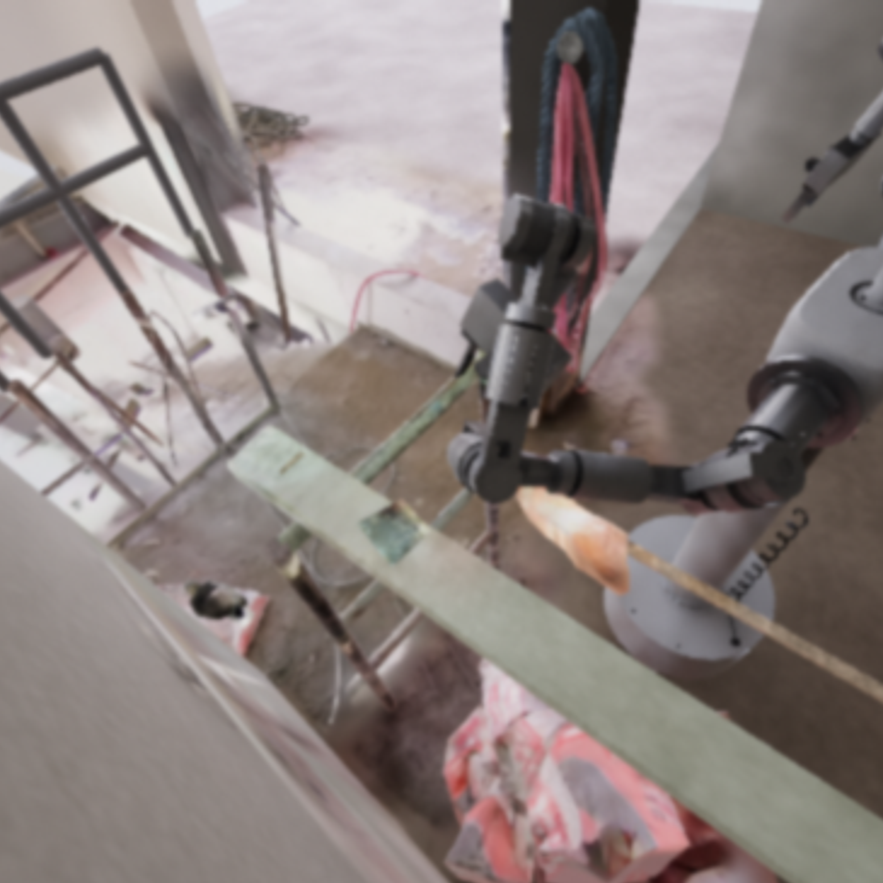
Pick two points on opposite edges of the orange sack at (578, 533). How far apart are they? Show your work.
Actual size ≈ 12.0 cm
Opposite edges: (566, 552), (591, 513)
Apparent size = √((591 − 566)² + (552 − 513)²) = 46 px
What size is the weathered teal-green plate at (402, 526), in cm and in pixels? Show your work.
Actual size ≈ 8.3 cm
Opposite edges: (375, 544), (415, 513)
Apparent size = √((415 − 375)² + (544 − 513)²) = 51 px
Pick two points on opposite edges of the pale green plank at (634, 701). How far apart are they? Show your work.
Actual size ≈ 11.7 cm
Opposite edges: (605, 747), (653, 672)
Apparent size = √((653 − 605)² + (747 − 672)²) = 89 px
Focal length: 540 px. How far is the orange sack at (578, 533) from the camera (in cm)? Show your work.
Distance from the camera = focal length × actual size ÷ apparent size = 540 × 12.0 ÷ 46 = 140.9 cm
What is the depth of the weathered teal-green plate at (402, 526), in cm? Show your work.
Distance from the camera = focal length × actual size ÷ apparent size = 540 × 8.3 ÷ 51 = 87.9 cm
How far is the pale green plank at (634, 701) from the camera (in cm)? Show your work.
Distance from the camera = focal length × actual size ÷ apparent size = 540 × 11.7 ÷ 89 = 71.0 cm
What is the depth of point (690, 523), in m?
1.928
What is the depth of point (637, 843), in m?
1.007
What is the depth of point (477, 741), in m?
1.473
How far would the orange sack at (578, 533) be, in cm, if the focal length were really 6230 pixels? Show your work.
Distance from the camera = focal length × actual size ÷ apparent size = 6230 × 12.0 ÷ 46 = 1625.2 cm
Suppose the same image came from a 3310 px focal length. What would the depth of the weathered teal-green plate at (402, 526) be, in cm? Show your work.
Distance from the camera = focal length × actual size ÷ apparent size = 3310 × 8.3 ÷ 51 = 538.7 cm
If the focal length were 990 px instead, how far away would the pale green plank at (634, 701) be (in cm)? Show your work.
Distance from the camera = focal length × actual size ÷ apparent size = 990 × 11.7 ÷ 89 = 130.1 cm
